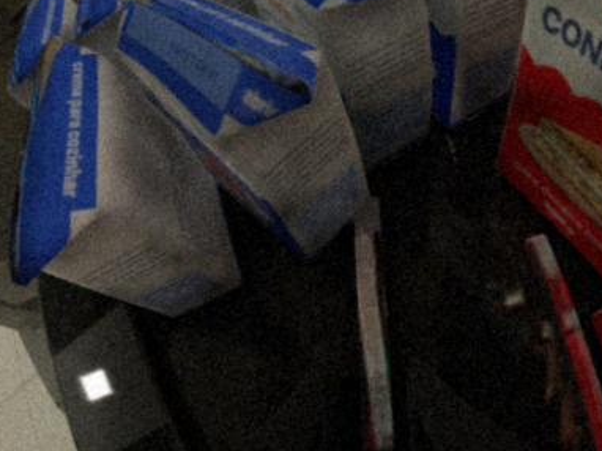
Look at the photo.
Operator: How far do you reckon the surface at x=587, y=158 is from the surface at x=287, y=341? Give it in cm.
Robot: 11.3 centimeters
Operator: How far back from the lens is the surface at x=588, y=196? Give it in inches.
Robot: 3.7 inches
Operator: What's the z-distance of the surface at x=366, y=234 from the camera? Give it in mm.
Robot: 140 millimeters
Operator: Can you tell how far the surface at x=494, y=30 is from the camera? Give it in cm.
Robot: 11.0 centimeters
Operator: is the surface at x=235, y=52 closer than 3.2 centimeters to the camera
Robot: no
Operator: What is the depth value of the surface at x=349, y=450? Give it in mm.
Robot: 116 millimeters
